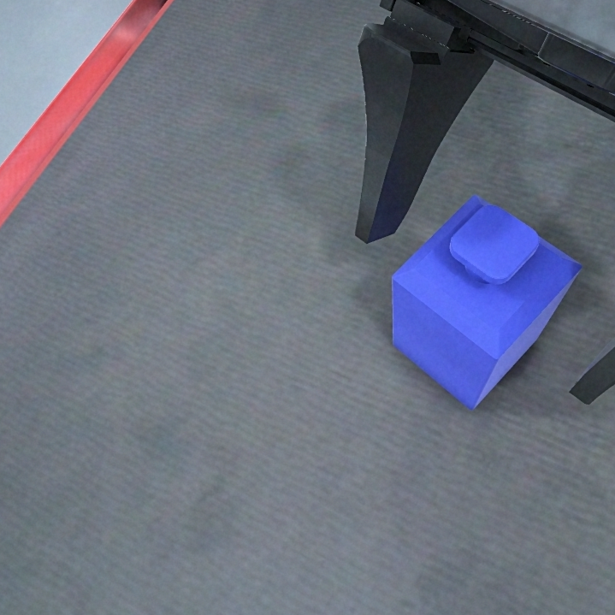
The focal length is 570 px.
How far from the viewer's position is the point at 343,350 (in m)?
0.27

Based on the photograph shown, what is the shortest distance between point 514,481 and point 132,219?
0.23 metres

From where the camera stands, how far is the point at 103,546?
0.24 m

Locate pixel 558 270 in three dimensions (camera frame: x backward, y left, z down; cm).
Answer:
(-18.7, -8.3, -1.2)

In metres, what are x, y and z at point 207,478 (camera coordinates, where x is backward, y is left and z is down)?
(-0.249, 0.044, 0.075)

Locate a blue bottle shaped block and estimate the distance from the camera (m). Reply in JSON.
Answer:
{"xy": [493, 291], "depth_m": 0.186}

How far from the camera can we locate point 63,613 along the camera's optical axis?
0.770ft

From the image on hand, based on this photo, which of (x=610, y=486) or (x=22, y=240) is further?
(x=22, y=240)

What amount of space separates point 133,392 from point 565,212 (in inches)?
8.94

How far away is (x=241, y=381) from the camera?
0.27 meters

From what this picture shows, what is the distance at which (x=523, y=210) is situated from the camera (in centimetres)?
28.1

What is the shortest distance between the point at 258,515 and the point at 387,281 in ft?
0.40

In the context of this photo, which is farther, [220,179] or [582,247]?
[220,179]

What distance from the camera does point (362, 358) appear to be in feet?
0.86

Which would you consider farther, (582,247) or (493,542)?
(582,247)

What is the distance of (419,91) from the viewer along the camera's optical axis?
17.6cm

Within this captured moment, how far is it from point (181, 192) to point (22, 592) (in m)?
0.21

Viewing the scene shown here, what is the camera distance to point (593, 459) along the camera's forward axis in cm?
23.0
